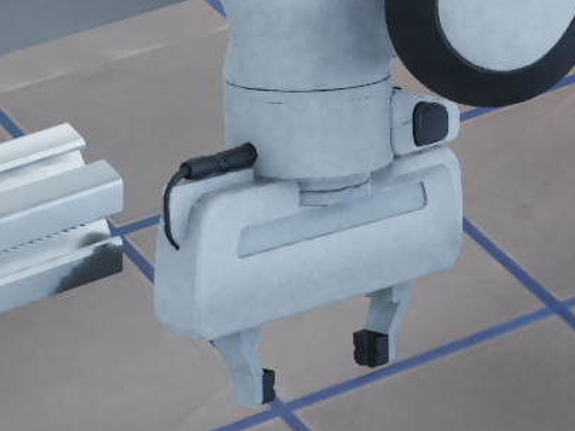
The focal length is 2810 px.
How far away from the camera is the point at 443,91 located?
4.464ft

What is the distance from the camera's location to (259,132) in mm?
1433

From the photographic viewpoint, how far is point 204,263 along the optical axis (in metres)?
1.40

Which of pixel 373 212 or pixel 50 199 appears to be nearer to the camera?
pixel 50 199

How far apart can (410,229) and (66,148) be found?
81.1cm

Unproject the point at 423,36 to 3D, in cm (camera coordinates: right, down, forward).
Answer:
(6.5, -8.6, 133.8)

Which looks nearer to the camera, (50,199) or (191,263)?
(50,199)

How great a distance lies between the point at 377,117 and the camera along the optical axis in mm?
1441

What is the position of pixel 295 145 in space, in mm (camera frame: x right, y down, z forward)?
(4, -35, 1427)

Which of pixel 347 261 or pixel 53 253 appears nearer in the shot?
pixel 53 253

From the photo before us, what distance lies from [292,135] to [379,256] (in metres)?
0.10

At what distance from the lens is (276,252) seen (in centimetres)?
144.0

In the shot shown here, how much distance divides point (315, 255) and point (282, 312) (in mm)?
36

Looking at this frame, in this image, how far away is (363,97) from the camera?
4.694 ft

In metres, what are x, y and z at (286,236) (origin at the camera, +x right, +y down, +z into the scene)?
(0.000, 0.011, 1.447)

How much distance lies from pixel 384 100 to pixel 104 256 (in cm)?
74.6

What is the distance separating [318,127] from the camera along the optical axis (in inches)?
56.07

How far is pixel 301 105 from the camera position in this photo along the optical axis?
1.42 m

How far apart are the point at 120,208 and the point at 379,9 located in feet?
2.43

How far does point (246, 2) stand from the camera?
4.660 ft

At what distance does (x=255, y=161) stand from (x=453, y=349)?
0.61 m
